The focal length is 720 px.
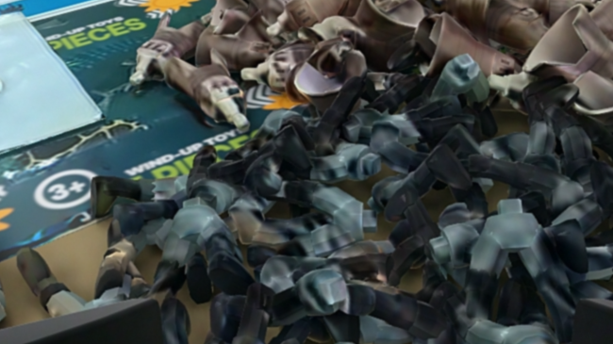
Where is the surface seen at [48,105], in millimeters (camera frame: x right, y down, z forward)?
(-119, -31, 343)

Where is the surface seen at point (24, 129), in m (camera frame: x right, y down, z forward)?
(-0.124, -0.019, 0.327)

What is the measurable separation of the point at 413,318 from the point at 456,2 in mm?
171

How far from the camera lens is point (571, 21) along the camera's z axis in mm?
275

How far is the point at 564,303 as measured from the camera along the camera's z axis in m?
0.20

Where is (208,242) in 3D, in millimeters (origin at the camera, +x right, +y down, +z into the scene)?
(-30, 22, 228)

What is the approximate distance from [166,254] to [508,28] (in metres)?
0.18

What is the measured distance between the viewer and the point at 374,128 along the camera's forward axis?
0.26m

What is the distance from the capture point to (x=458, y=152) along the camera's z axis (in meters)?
0.26

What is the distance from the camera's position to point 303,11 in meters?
0.34

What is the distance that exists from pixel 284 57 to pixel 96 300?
0.500ft

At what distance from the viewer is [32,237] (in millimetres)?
274

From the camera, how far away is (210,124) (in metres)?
0.33

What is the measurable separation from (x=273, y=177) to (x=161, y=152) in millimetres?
79

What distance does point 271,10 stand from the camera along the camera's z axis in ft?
1.15

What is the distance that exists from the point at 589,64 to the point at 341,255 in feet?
0.40

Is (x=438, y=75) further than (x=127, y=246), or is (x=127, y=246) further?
(x=438, y=75)

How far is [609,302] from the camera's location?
0.07 m

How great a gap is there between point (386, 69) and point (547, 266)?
0.15 m
